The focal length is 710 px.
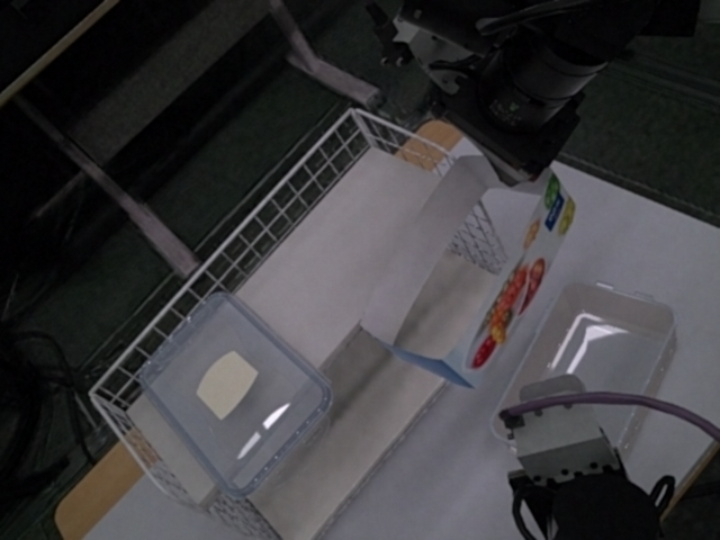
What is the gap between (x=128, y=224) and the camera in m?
2.321

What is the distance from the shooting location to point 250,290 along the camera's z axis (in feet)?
2.439

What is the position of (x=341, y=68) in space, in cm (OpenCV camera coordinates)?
(-6.0, -65.6, 230.2)

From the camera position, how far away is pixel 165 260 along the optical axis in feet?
7.015

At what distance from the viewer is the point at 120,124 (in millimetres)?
2097

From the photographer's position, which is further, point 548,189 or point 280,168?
point 280,168

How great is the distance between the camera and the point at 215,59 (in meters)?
2.177

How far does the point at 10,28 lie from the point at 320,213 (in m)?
1.293

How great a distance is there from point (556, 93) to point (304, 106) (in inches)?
74.91

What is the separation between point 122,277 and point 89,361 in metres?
0.287

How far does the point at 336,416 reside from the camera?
0.830 meters

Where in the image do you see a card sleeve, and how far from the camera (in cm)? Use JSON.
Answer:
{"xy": [519, 278], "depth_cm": 54.0}

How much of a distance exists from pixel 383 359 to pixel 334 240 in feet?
0.613

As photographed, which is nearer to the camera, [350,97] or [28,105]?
[28,105]

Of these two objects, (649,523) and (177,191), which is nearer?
(649,523)

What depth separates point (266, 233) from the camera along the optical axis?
201.6cm

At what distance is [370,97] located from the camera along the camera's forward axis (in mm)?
2109

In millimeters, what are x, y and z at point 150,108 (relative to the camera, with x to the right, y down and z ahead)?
(-630, -485, 2128)
